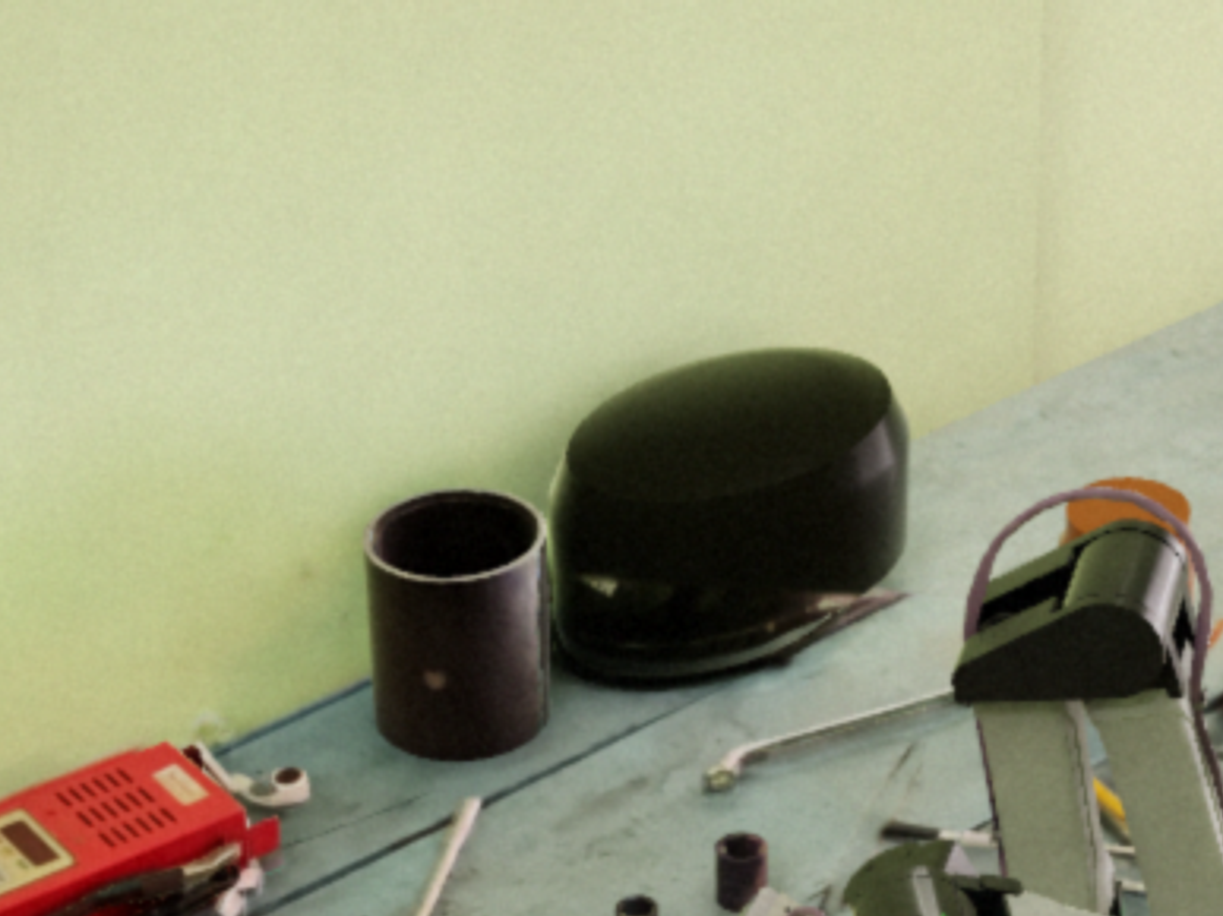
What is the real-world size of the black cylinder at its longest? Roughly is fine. Roughly 0.2 metres.
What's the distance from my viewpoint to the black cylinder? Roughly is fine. Roughly 3.3 metres.
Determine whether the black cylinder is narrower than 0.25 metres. Yep.
